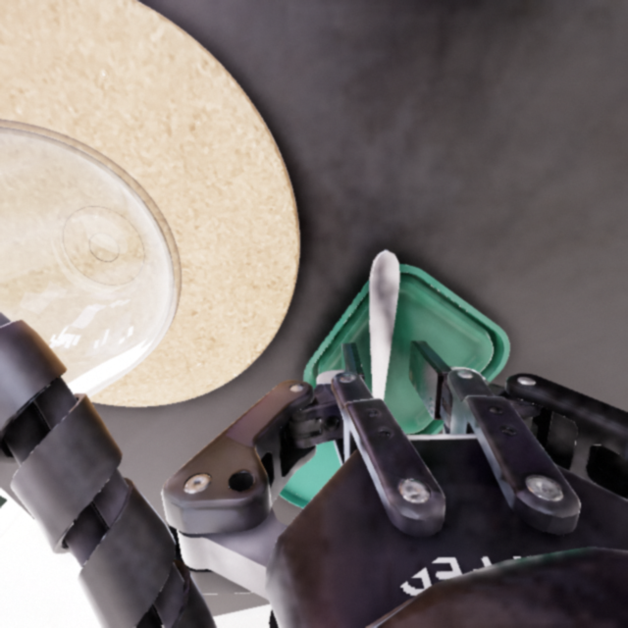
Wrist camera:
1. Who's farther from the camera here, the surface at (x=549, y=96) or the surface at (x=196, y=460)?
surface at (x=549, y=96)
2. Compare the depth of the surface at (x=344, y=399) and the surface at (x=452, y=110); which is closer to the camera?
surface at (x=344, y=399)
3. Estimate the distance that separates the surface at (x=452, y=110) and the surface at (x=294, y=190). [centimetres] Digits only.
7.3
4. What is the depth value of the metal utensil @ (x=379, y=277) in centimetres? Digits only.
14.5
